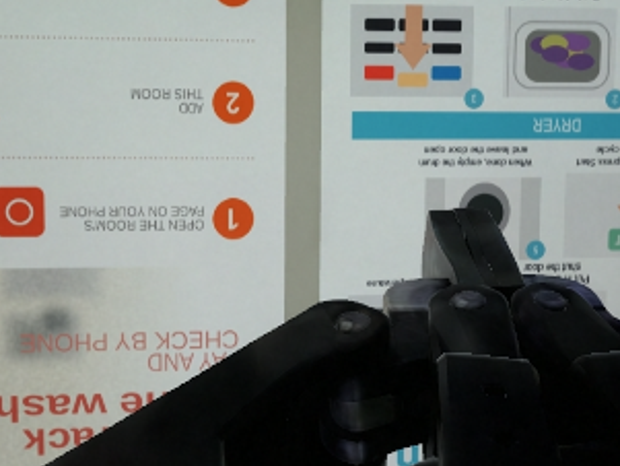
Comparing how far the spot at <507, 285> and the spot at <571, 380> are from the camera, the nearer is the spot at <571, 380>.
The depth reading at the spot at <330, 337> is 11.5 cm.
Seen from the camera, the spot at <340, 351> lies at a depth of 11.2 cm.
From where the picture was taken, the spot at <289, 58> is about 67.5 cm away.
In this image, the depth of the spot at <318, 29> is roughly 67.6 cm.
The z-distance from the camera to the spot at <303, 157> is 68.3 cm.
